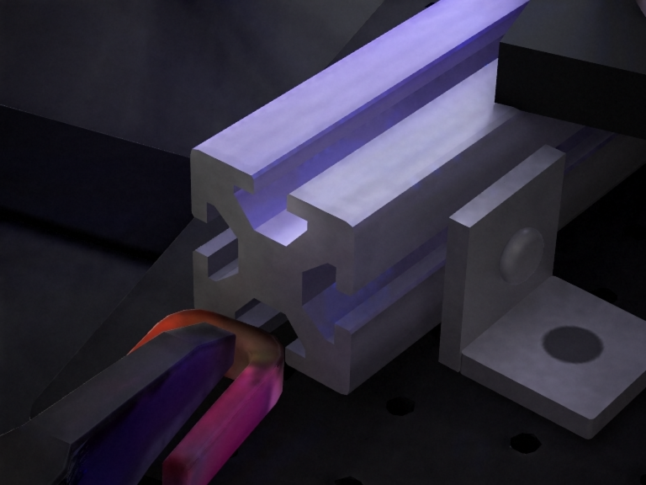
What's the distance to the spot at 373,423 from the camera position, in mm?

The range from the camera to the spot at 373,423 is 366 millimetres.

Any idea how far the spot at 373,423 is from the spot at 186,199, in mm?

Measured in 3D, the distance from the spot at 373,423 to the spot at 186,199 is 99 millimetres.

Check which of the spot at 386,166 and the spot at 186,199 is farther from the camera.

Comparing the spot at 386,166 with the spot at 186,199, the object at greater depth is the spot at 186,199.

